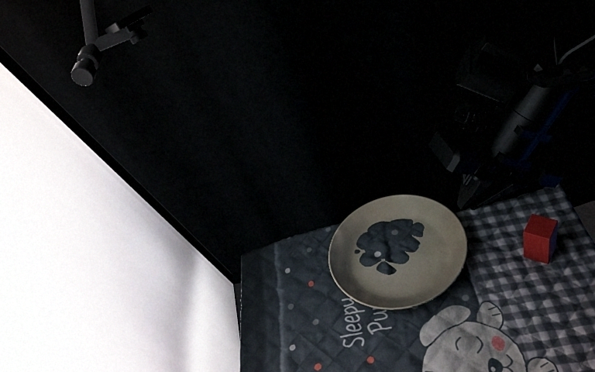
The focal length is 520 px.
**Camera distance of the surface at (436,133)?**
Around 25.9 inches

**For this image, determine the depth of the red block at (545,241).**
Around 25.7 inches

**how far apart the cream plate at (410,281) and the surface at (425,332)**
Around 3.1 inches

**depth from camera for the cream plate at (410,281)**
Around 28.6 inches

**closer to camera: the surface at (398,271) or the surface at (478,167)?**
The surface at (478,167)

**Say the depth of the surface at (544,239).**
Around 25.6 inches

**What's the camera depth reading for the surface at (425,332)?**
Around 26.5 inches

